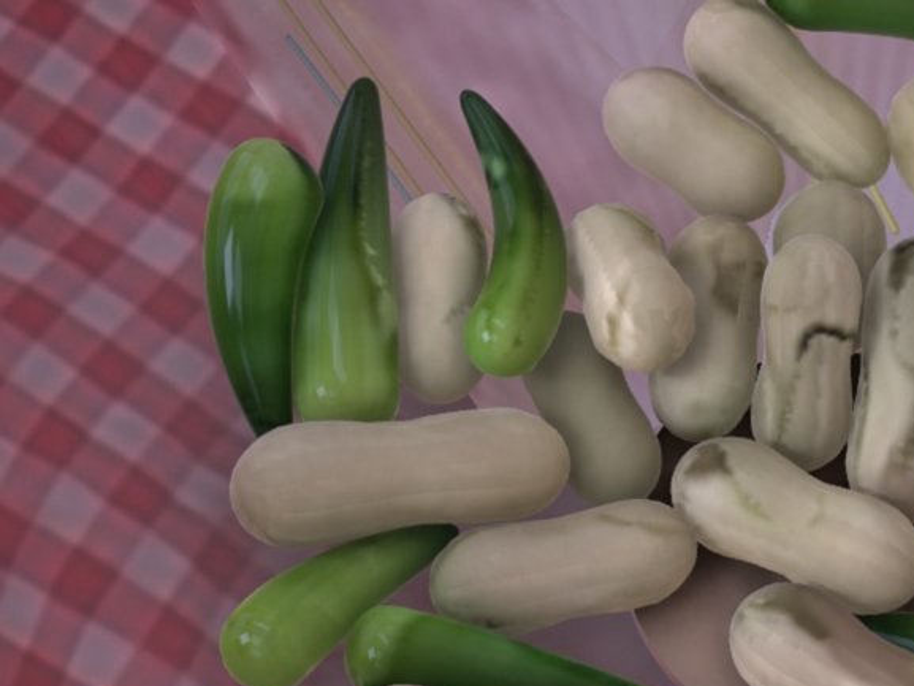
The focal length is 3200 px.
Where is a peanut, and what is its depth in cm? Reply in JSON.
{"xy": [876, 683], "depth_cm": 41.7}
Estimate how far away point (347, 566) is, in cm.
42.0
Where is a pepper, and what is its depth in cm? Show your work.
Pixel: (257, 331)
Edge pixels: (237, 402), (275, 139)
Span in pixels = √((275 - 237)² + (402 - 139)²) = 266 px
Real span ≈ 3.6 cm
Distance from the camera = focal length · real span / span in pixels = 3200 · 3.6 / 266 = 43.3 cm
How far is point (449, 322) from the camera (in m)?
0.437
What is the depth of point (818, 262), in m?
0.431
